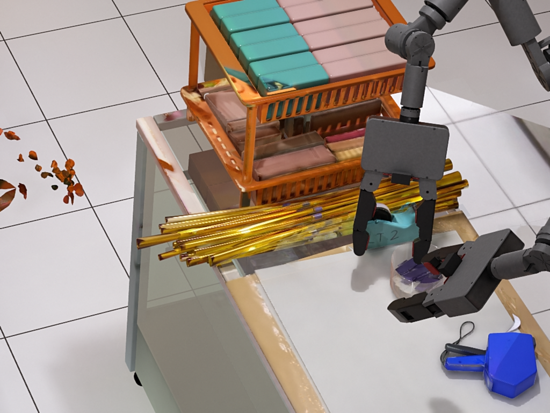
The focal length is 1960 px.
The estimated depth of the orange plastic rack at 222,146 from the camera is 4.42 m.
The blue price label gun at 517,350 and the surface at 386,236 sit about 0.42 m from each other.
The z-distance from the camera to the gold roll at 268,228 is 4.29 m.
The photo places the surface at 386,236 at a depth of 4.34 m.
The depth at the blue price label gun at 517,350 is 4.10 m.
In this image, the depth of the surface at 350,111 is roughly 4.53 m.
